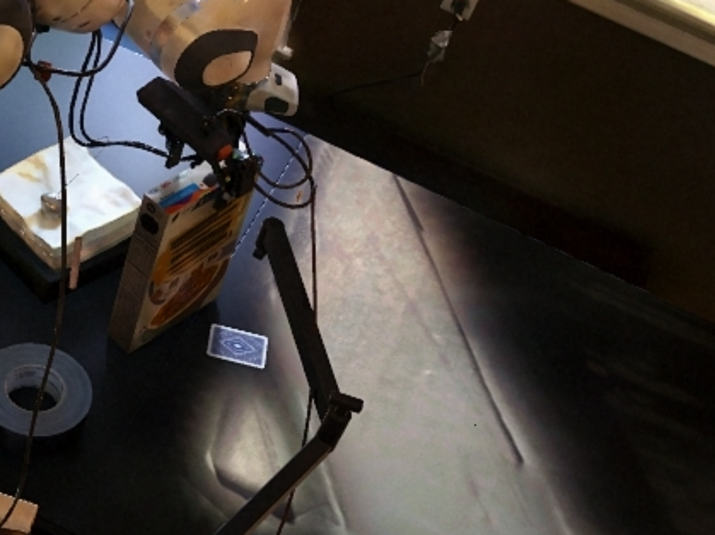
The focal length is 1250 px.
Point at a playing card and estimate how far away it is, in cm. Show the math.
Location: (243, 343)
Edge pixels: (210, 339), (265, 353)
Size in pixels = sqrt((265 - 210)^2 + (353 - 339)^2) = 57 px
Real size ≈ 8.7 cm
Distance = focal length * real size / size in pixels = 1250 * 8.7 / 57 = 190.8 cm
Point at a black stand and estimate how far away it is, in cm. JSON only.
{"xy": [40, 271], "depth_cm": 182.5}
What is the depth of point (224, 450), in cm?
174.7
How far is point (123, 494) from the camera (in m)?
1.655
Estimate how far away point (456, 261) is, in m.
2.146
